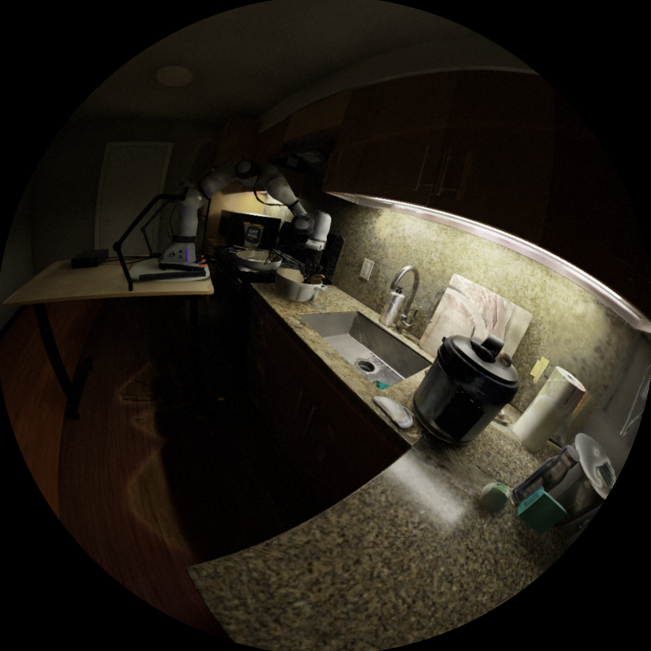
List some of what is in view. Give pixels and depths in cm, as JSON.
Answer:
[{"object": "white pot", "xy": [289, 278], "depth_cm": 125.2}, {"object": "soap bottle", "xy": [391, 305], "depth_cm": 108.6}, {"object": "pressure cooker", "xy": [455, 398], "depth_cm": 45.1}, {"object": "cupboard door", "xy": [353, 136], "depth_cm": 90.6}, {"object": "paper towel roll", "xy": [545, 413], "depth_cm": 45.5}]

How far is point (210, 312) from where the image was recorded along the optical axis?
5.942ft

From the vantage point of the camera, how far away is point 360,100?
814mm

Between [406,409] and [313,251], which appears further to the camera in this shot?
[313,251]

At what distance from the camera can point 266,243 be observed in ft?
6.61

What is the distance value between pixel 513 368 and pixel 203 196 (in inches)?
57.34

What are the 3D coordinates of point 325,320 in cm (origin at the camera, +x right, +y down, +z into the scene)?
(0.2, -2.7, 112.0)

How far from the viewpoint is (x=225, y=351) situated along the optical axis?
1.49 meters

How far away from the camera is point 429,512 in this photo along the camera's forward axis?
1.025 feet

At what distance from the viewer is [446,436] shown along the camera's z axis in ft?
1.58

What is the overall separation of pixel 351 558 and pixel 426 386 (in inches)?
17.96

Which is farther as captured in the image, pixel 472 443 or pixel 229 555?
pixel 472 443

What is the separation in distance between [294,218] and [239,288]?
493mm

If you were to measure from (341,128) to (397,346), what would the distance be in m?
1.26

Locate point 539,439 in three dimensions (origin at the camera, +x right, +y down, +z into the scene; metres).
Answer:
(0.729, 0.389, 0.456)

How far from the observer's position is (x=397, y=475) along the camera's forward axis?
15.48 inches

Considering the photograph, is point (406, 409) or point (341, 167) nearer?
point (406, 409)

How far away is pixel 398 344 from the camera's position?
1.04 meters
